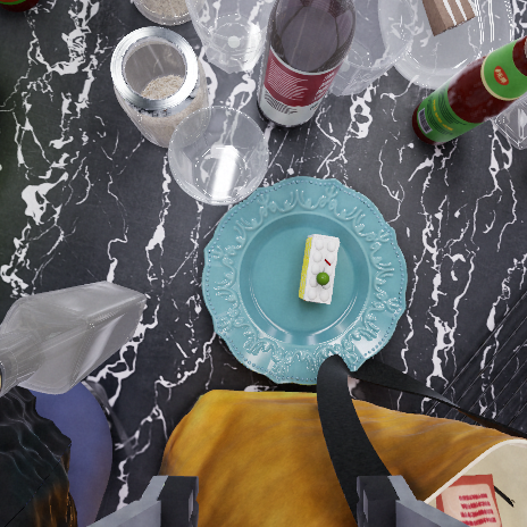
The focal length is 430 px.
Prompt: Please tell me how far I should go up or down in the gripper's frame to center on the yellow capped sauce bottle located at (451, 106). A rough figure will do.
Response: Up by 21 centimetres

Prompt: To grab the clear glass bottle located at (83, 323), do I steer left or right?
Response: Left

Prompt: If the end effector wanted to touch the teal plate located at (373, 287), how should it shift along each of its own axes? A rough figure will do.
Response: Right by 10 centimetres, then up by 5 centimetres, then forward by 30 centimetres

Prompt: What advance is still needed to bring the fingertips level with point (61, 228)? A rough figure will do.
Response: Roughly 29 centimetres

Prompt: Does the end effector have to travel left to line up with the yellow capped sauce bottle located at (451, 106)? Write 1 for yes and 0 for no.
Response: 0

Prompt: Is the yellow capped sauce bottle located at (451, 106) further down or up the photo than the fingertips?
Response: Up

